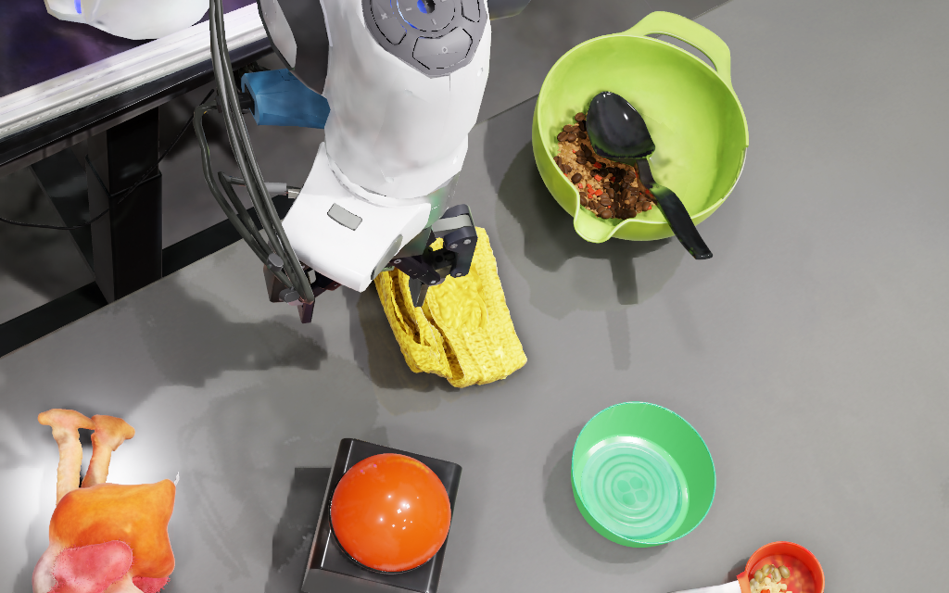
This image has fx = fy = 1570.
Tell me if the green container seen at column 653, row 448 would slide into a 30 centimeters opening without touching the sides.
(a) Yes
(b) No

a

Need to know the nearer one: the green container seen at column 653, row 448 or the push button box.
(a) the green container
(b) the push button box

b

